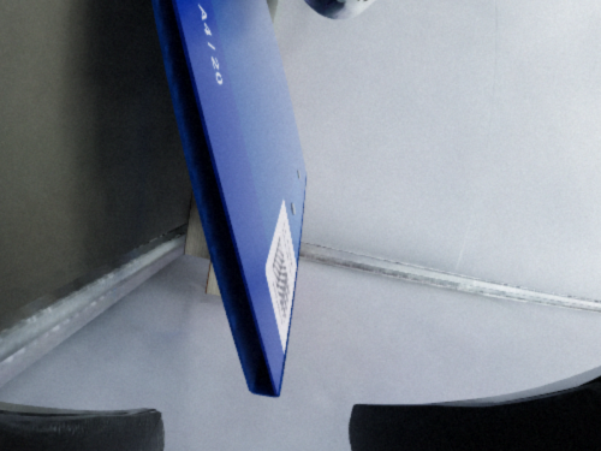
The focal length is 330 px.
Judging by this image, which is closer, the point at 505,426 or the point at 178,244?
the point at 505,426

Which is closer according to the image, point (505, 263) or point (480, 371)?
point (480, 371)

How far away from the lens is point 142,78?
11.9cm

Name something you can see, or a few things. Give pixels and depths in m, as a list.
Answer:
- blue folder (230, 59): 0.100 m

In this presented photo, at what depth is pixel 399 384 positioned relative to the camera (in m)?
0.204

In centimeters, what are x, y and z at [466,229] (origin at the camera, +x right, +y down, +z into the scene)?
(29.6, 0.9, 53.5)

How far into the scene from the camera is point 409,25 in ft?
1.573

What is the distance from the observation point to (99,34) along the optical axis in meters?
0.079

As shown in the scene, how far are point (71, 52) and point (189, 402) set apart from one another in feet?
0.519

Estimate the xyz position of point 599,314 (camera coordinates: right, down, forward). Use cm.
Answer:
(70.0, 20.6, 52.4)

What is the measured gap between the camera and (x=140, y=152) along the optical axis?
136mm

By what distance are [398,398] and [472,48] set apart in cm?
58.0

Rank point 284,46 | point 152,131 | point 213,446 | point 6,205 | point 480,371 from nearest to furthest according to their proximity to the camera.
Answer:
point 6,205 < point 213,446 < point 152,131 < point 480,371 < point 284,46

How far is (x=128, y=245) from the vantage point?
5.67 inches

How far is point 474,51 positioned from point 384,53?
185 millimetres

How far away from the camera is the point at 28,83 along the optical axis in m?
0.056

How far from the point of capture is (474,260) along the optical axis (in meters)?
0.544

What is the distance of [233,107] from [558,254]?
73.9 cm
